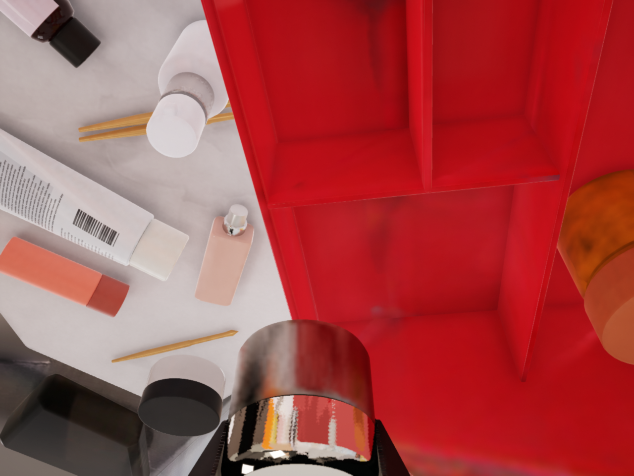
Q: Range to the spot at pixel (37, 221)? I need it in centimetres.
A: 37 centimetres
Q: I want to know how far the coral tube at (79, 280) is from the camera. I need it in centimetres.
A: 42 centimetres
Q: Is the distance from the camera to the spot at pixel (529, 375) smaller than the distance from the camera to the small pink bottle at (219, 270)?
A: yep
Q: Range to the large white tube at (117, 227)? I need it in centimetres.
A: 36 centimetres
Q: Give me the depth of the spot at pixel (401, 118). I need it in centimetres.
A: 17 centimetres
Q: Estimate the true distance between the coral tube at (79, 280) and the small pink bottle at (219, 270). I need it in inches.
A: 5 inches
